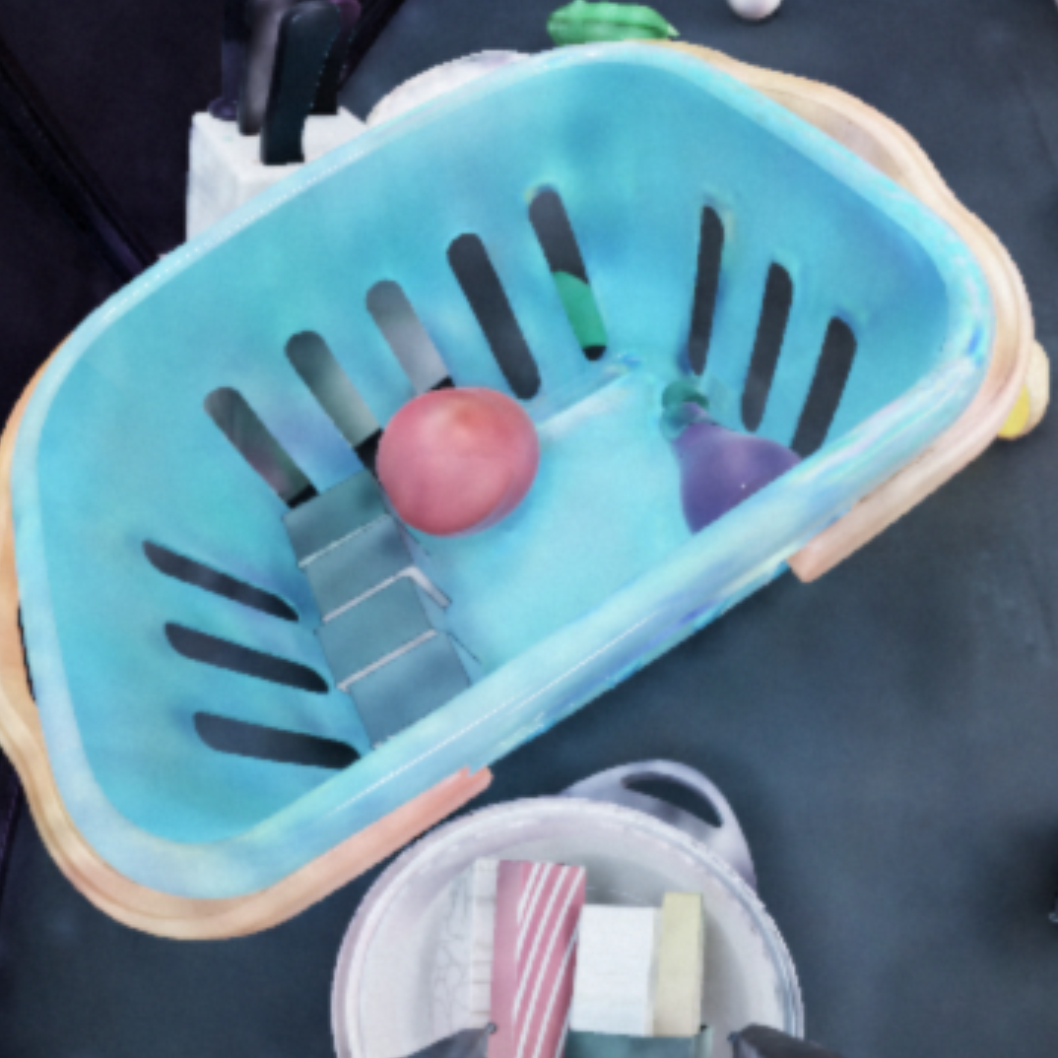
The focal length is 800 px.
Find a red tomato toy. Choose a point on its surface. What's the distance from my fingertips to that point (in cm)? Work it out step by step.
Where the fingertips would meet: at (612, 1043), depth ≈ 11.0 cm
Red tomato toy: at (444, 468), depth ≈ 25.9 cm
Ahead = object depth − fingertip depth = 25.9 − 11.0 = 14.9 cm
Right of the fingertips ≈ -5.5 cm
Down from the fingertips ≈ -10.2 cm
Distance = √(ahead² + right² + down²) = √(14.9² + (-5.5)² + (-10.2)²) = 18.9 cm
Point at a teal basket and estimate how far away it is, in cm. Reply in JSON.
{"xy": [131, 379], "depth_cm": 21.9}
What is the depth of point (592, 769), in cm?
25.2
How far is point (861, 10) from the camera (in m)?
0.438
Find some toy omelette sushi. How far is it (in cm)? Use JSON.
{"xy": [645, 1047], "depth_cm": 17.1}
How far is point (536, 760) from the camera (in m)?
0.256
